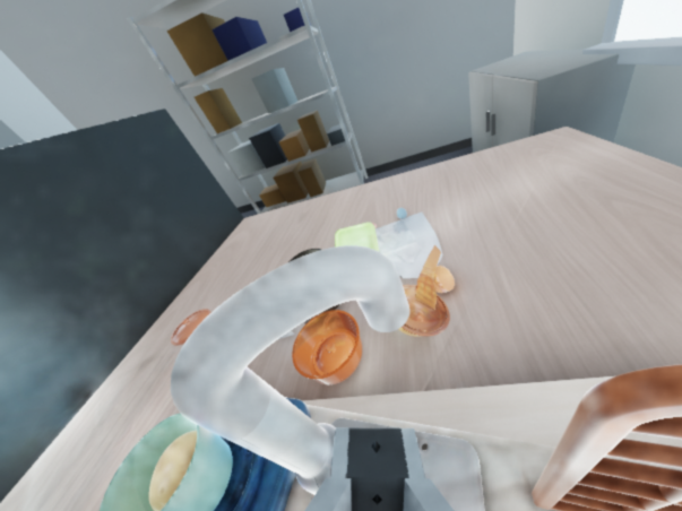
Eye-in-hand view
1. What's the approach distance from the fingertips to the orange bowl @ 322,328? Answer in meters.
About 0.248 m.
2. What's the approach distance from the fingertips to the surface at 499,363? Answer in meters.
About 0.158 m.
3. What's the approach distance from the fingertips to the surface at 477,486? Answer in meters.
About 0.018 m.
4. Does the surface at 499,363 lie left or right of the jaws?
Right, as far as I can tell.
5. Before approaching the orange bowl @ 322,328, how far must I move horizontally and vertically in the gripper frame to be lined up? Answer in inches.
Move 2.5 in to the left and 4.5 in down.
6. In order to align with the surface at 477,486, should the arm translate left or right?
It's right for the surface at 477,486.
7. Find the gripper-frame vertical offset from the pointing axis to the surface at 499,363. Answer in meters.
In the tool frame, the vertical correction needed to align with the surface at 499,363 is 0.099 m down.
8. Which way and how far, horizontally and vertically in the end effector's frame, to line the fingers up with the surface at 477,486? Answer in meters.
Aligning the claw with the surface at 477,486 in the end effector's frame takes 0.054 m to the right and 0.054 m down.
